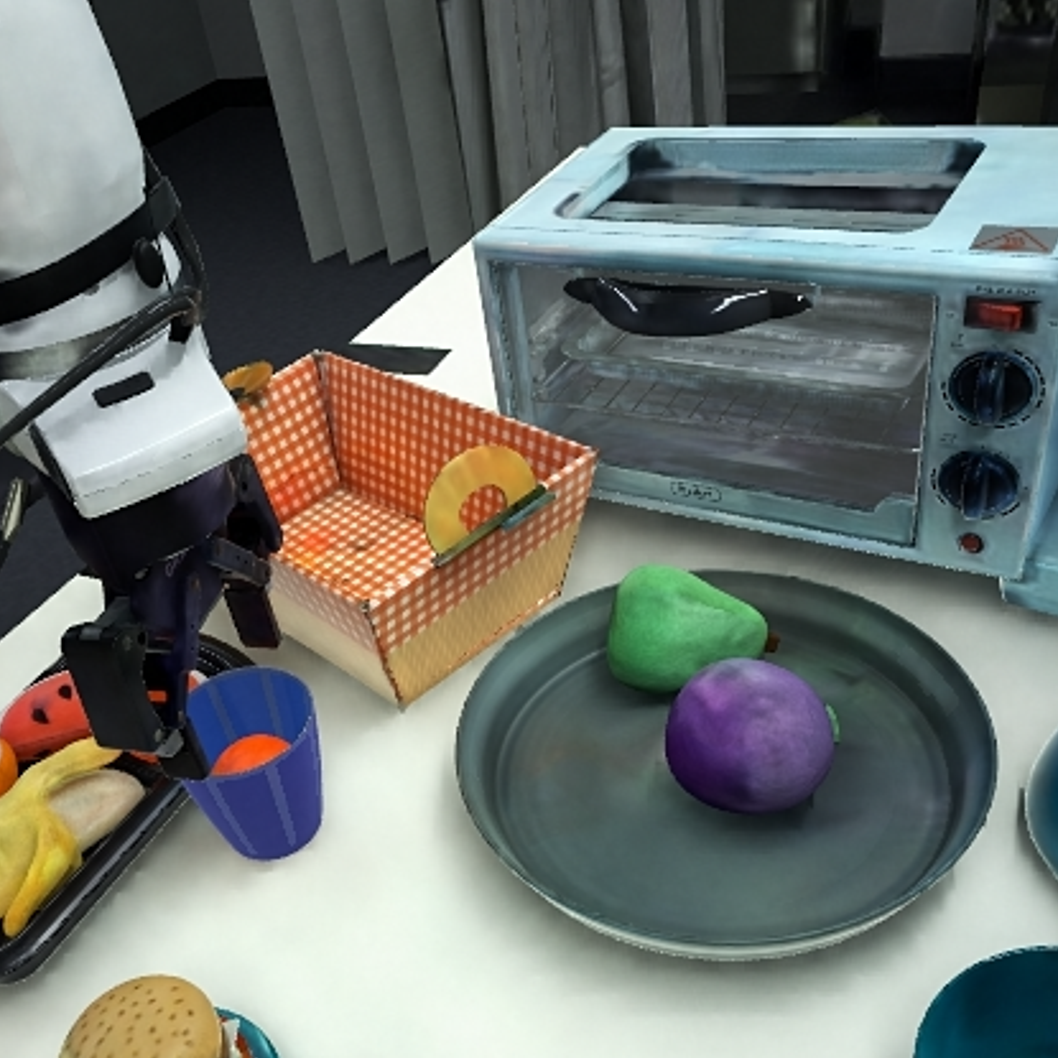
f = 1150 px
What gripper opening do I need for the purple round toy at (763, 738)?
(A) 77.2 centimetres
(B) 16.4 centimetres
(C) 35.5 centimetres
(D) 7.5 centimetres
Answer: D
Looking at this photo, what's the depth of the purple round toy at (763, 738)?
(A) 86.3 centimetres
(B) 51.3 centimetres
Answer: B
